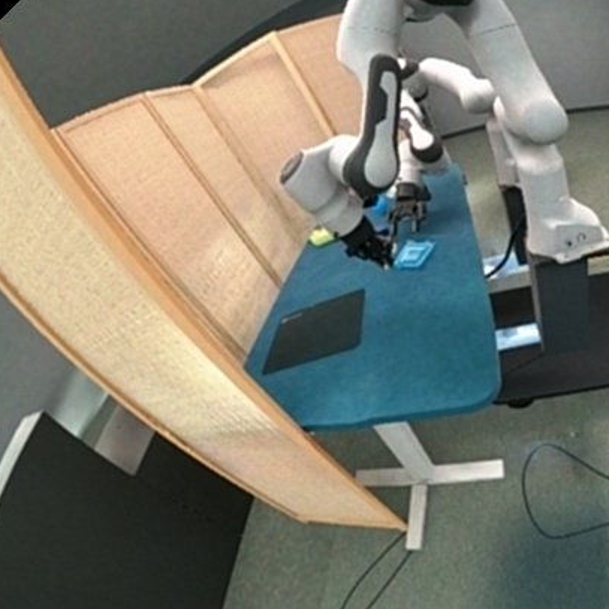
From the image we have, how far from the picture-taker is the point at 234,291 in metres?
1.48

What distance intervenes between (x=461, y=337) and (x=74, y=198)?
72.2cm

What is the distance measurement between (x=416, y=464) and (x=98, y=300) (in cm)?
104.8

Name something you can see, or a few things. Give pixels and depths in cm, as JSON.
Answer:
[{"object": "folding screen", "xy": [207, 238], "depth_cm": 142.8}]

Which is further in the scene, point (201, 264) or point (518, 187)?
point (201, 264)

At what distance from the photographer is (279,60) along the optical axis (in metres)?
1.57

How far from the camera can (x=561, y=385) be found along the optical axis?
93.2cm

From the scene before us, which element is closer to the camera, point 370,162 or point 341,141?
point 370,162

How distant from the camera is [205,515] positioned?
4.104 ft

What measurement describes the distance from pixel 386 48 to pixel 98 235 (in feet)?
1.78

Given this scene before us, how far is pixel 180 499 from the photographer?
1.19 meters

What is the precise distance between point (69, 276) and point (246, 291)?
100.0 cm

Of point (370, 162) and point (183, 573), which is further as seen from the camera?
point (183, 573)

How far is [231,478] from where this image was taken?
3.397 ft

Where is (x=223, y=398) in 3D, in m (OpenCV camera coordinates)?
(-0.169, 0.186, 0.685)

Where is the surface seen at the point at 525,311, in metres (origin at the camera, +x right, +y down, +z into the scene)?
(0.926, -0.002, 1.270)

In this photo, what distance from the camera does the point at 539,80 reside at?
46.1 cm

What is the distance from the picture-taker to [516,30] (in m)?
0.43
